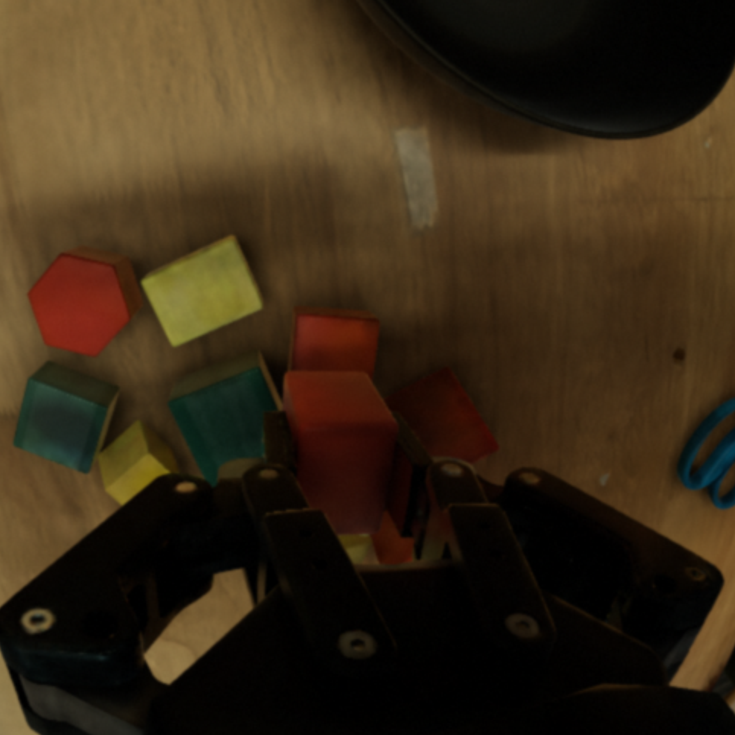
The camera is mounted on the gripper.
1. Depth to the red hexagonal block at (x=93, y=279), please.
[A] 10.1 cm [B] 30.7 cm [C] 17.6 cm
[C] 17.6 cm
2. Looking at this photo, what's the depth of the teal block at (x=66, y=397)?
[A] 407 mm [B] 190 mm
[B] 190 mm
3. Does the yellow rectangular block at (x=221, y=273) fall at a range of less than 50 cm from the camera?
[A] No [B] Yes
[B] Yes
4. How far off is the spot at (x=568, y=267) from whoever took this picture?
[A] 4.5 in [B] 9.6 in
[B] 9.6 in
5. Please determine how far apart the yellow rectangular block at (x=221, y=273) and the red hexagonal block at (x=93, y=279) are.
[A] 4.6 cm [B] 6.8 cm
[A] 4.6 cm
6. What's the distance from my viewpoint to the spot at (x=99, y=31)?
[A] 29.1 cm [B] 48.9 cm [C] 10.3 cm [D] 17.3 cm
[D] 17.3 cm
